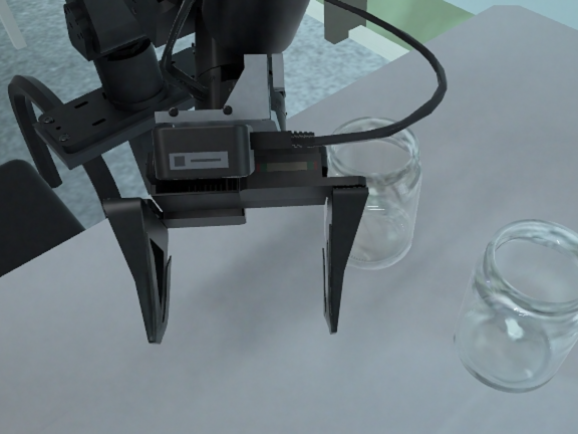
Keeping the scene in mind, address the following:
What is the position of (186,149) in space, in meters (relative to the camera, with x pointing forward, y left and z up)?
(0.240, 0.044, 0.029)

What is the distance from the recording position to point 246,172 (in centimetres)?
24.5

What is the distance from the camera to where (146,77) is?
57.4cm

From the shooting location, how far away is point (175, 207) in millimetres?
340

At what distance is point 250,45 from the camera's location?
0.306 meters

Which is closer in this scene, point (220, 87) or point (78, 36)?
point (220, 87)

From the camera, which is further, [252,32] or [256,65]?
[252,32]

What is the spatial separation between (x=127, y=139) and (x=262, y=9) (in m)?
0.351

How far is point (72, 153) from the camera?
564 millimetres

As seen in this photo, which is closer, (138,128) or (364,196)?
(364,196)

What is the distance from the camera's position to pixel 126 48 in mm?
553

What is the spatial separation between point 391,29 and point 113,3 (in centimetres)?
25.2

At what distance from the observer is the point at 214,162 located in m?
0.241

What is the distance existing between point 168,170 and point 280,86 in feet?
0.204

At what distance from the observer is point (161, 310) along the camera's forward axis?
32.1cm

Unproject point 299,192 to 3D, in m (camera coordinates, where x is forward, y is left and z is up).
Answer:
(0.309, -0.006, 0.014)

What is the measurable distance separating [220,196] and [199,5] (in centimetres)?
12.7

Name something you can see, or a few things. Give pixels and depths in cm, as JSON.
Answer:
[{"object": "clear glass jar", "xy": [519, 326], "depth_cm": 32.3}]
